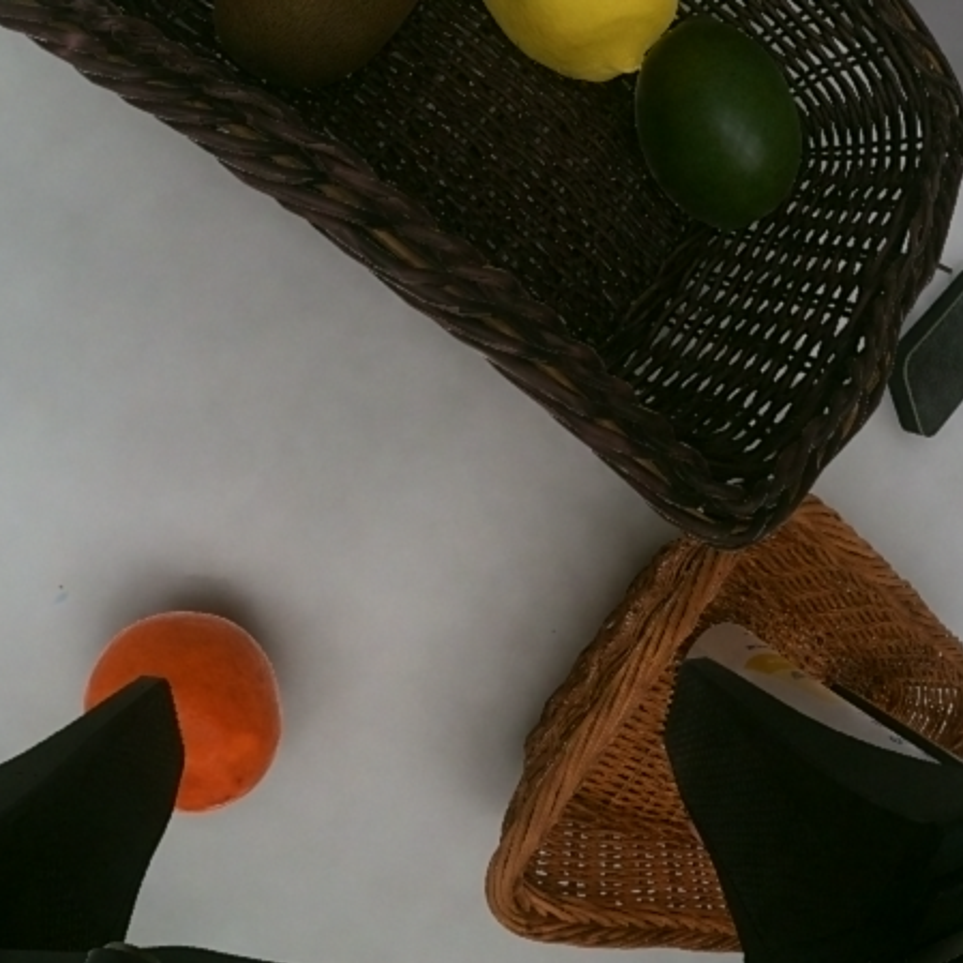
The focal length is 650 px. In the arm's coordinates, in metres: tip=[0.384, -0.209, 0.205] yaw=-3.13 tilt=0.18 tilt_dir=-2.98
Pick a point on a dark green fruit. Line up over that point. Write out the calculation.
Dark green fruit: pixel (704, 110)
Where the gripper would land: (357, 524)
Gap right in the image: about 0.104 m
Gap up in the image: about 0.140 m
Image right, in the arm's axes = (cos(yaw), sin(yaw)) = (cos(-3.13), sin(-3.13)) = (-1.000, -0.012)
Image up, in the arm's axes = (-sin(yaw), cos(yaw)) = (0.012, -1.000)
Move = gap right * image right + gap up * image up = 0.104 * (-1.000, -0.012) + 0.140 * (0.012, -1.000) = (-0.102, -0.141) m
Goal = tip + move = (0.384, -0.209) + (-0.102, -0.141) = (0.282, -0.350) m
Length of the move = sqrt((-0.102)^2 + (-0.141)^2) = 0.174 m
Lined up already (within 0.02 m)? 0.174 >= 0.02, so no
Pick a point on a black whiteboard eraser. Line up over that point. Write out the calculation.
Black whiteboard eraser: pixel (938, 352)
Where the gripper would land: (357, 524)
Gap right in the image: about 0.295 m
Gap up in the image: about 0.070 m
Image right, in the arm's axes = (cos(yaw), sin(yaw)) = (cos(-3.13), sin(-3.13)) = (-1.000, -0.012)
Image up, in the arm's axes = (-sin(yaw), cos(yaw)) = (0.012, -1.000)
Move = gap right * image right + gap up * image up = 0.295 * (-1.000, -0.012) + 0.070 * (0.012, -1.000) = (-0.294, -0.074) m
Goal = tip + move = (0.384, -0.209) + (-0.294, -0.074) = (0.090, -0.283) m
Length of the move = sqrt((-0.294)^2 + (-0.074)^2) = 0.303 m
Lined up already (within 0.02 m)? 0.303 >= 0.02, so no
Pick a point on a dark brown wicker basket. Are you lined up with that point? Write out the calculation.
Dark brown wicker basket: pixel (104, 41)
Where the gripper would land: (357, 524)
Gap right in the image: about -0.055 m
Gap up in the image: about 0.136 m
Image right, in the arm's axes = (cos(yaw), sin(yaw)) = (cos(-3.13), sin(-3.13)) = (-1.000, -0.012)
Image up, in the arm's axes = (-sin(yaw), cos(yaw)) = (0.012, -1.000)
Move = gap right * image right + gap up * image up = -0.055 * (-1.000, -0.012) + 0.136 * (0.012, -1.000) = (0.057, -0.135) m
Goal = tip + move = (0.384, -0.209) + (0.057, -0.135) = (0.441, -0.344) m
Length of the move = sqrt(0.057^2 + (-0.135)^2) = 0.147 m
Lined up (within 0.02 m)? 0.147 >= 0.02, so no
